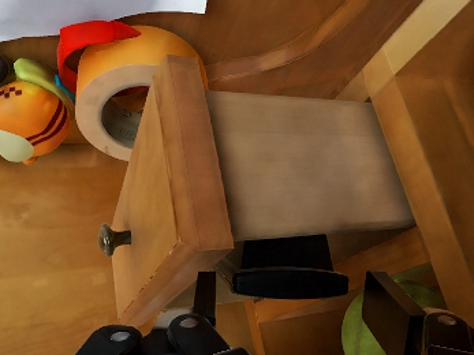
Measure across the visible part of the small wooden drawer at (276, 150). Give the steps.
Physical span ≈ 15.4 cm
Opposite edges: (118, 200), (378, 119)
Span in the image = √((378 - 118)² + (200 - 119)²) = 272 px
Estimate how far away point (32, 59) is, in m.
0.348
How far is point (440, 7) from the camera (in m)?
0.171
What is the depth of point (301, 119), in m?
0.193
